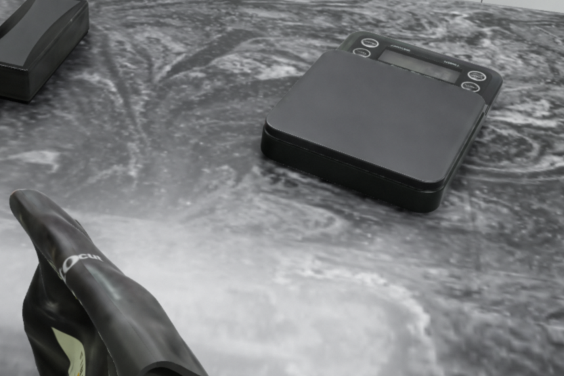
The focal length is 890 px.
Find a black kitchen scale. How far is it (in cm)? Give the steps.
Location: (344, 131)
Edges: (295, 82), (470, 147)
Apparent size = √((470 − 295)² + (147 − 82)²) = 187 px
True size ≈ 13.1 cm
Depth = focal length × true size ÷ apparent size = 890 × 13.1 ÷ 187 = 62.3 cm
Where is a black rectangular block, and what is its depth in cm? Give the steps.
Location: (15, 65)
Edges: (2, 23), (57, 68)
Apparent size = √((57 − 2)² + (68 − 23)²) = 71 px
True size ≈ 5.4 cm
Depth = focal length × true size ÷ apparent size = 890 × 5.4 ÷ 71 = 67.7 cm
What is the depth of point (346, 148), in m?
0.587
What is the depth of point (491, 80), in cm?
69.6
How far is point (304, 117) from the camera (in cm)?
61.2
